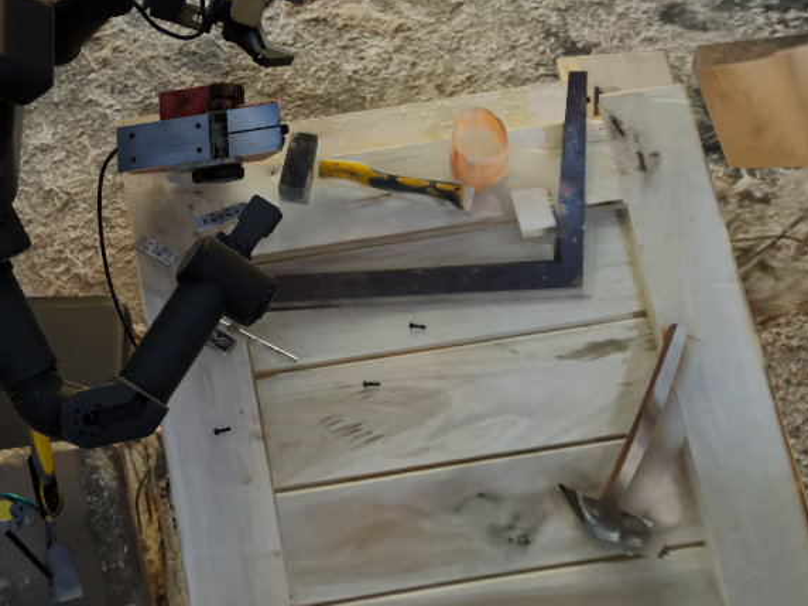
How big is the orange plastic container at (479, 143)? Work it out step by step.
Real size ≈ 12.9 cm
Opposite edges: (478, 107), (478, 192)
Apparent size = 192 − 107 = 85 px
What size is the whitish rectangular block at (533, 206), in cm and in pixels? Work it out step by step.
Real size ≈ 7.6 cm
Opposite edges: (529, 189), (541, 235)
Apparent size = √((541 − 529)² + (235 − 189)²) = 48 px
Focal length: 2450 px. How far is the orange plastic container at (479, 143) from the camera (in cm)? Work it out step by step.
Distance = focal length × real size / apparent size = 2450 × 12.9 / 85 = 371.8 cm
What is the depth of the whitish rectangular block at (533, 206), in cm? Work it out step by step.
Distance = focal length × real size / apparent size = 2450 × 7.6 / 48 = 387.9 cm
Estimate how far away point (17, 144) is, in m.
3.37
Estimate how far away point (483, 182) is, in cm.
371.4
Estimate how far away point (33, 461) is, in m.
3.63
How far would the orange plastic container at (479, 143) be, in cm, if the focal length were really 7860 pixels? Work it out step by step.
Distance = focal length × real size / apparent size = 7860 × 12.9 / 85 = 1192.9 cm
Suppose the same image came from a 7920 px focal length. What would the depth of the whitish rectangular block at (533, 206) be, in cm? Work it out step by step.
Distance = focal length × real size / apparent size = 7920 × 7.6 / 48 = 1254.0 cm
